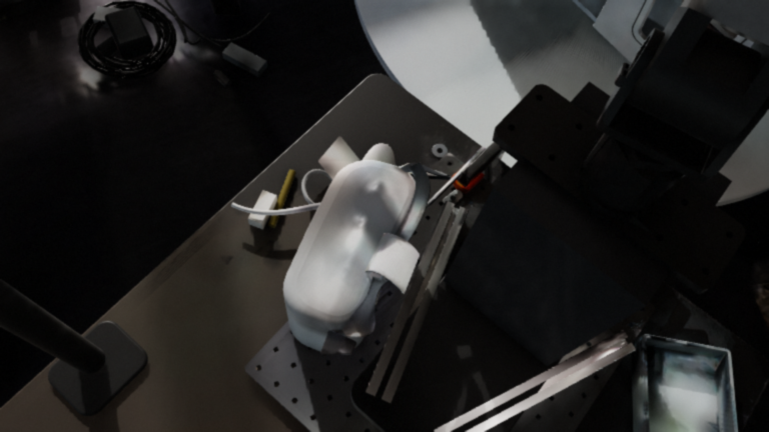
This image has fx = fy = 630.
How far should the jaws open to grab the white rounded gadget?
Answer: 0.11m
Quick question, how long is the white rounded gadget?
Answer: 0.20m
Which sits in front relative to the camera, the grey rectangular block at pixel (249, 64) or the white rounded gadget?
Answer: the white rounded gadget
